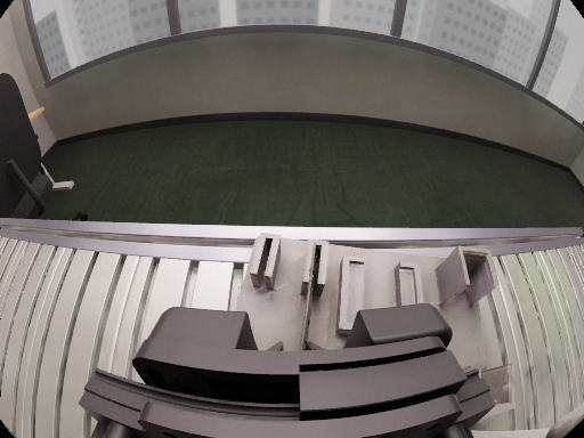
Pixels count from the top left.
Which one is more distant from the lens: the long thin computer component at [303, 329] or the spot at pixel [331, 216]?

I'd go with the spot at pixel [331, 216].

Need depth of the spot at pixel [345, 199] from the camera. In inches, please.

Its depth is about 55.0 inches.

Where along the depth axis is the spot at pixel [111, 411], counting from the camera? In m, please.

I'd estimate 0.025 meters.

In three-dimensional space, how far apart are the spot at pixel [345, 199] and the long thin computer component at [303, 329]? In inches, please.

roughly 51.7 inches

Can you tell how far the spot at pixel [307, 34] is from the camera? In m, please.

Maybe 1.391 meters.

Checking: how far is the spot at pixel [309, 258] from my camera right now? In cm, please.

Roughly 16.9 centimeters.

